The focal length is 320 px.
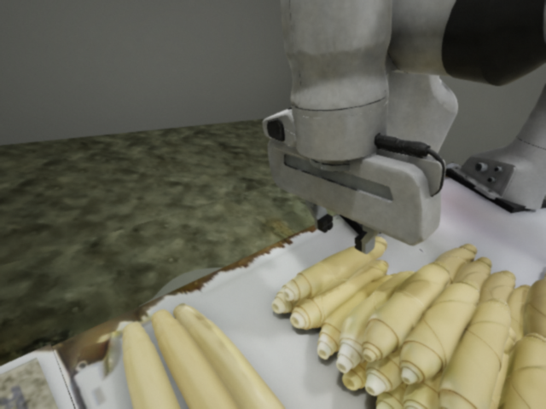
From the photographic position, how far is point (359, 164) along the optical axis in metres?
0.285

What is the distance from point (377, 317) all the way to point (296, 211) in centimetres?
196.4

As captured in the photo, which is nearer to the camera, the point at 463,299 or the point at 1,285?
the point at 463,299

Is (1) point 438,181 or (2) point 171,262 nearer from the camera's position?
(1) point 438,181

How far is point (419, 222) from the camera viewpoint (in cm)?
26.3

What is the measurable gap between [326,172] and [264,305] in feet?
0.578

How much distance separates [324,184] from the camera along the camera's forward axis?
33.5cm

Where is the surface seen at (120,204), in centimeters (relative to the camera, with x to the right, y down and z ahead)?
(-93.9, 0.3, 194.8)

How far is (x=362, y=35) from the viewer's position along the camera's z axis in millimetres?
229

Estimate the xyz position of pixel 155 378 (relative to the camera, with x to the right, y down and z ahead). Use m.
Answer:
(-0.098, 0.145, 0.263)

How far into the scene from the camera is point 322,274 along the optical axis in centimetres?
36.3

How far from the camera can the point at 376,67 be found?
0.252m

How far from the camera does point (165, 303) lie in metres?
0.356

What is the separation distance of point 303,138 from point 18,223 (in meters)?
1.928

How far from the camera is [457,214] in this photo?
2.270 feet

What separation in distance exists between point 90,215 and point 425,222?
194.4 centimetres

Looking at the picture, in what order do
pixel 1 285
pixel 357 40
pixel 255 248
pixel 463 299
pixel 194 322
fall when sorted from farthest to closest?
pixel 255 248 → pixel 1 285 → pixel 463 299 → pixel 194 322 → pixel 357 40
